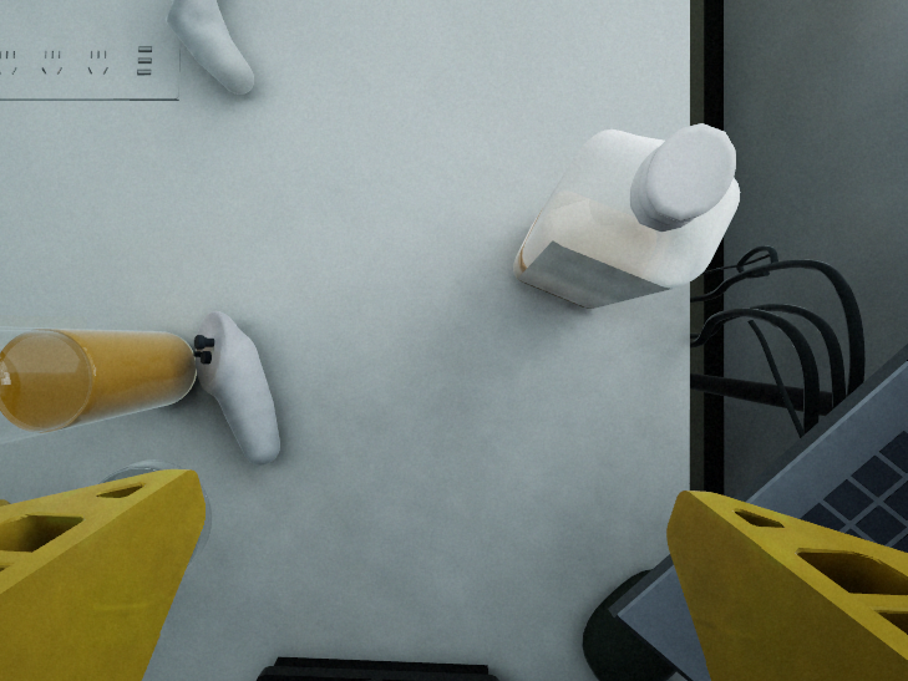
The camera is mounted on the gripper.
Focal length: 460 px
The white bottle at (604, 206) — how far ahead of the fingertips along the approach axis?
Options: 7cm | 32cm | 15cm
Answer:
15cm
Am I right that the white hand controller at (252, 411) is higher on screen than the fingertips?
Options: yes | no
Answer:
yes
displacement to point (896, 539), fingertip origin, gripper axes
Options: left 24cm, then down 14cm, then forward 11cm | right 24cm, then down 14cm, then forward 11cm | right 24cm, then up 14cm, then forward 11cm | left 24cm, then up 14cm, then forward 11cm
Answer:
right 24cm, then down 14cm, then forward 11cm
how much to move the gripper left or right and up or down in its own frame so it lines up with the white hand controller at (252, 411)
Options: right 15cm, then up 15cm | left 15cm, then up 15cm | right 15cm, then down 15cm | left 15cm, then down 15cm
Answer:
left 15cm, then down 15cm
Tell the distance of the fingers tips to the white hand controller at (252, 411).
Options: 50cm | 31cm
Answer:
31cm
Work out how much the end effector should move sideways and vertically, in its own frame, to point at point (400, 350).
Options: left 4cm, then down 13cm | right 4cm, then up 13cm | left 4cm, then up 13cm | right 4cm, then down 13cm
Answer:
left 4cm, then down 13cm
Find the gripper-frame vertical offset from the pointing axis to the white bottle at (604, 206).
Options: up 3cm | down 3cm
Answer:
up 3cm
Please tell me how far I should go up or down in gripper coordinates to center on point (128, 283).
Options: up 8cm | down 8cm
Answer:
down 8cm
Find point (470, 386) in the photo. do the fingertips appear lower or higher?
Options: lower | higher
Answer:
lower
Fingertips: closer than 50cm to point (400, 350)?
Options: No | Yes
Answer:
Yes
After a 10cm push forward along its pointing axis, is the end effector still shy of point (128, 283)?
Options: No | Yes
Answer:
Yes
